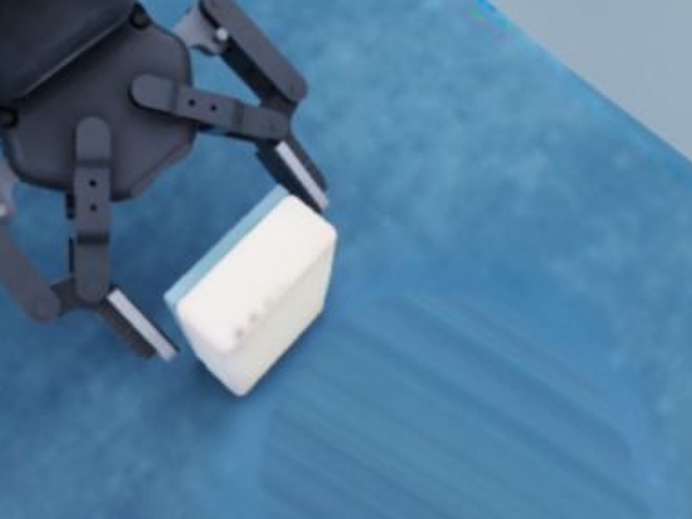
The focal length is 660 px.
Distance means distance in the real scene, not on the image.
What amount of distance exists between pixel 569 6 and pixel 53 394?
1391mm

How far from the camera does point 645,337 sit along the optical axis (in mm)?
383

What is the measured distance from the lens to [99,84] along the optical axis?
0.799 ft

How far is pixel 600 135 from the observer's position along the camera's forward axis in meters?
0.426

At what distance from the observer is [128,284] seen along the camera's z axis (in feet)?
1.169

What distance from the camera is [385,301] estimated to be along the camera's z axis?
0.371 m

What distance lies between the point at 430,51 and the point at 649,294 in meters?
0.202

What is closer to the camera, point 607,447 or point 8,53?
point 8,53

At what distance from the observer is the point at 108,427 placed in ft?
1.086

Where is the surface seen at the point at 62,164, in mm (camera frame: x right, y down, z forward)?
(-106, -35, 239)

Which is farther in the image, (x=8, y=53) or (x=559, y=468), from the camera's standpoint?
(x=559, y=468)

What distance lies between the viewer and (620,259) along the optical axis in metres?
0.398

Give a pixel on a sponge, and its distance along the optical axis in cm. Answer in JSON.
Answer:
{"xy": [234, 332], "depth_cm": 24.6}

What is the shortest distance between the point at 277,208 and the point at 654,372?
0.242 meters

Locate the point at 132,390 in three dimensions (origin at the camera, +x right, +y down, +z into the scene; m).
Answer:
(-0.111, 0.068, 0.338)

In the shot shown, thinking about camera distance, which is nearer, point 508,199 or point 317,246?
point 317,246

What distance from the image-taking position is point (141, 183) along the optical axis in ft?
0.838

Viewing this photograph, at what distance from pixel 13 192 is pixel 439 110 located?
261 millimetres
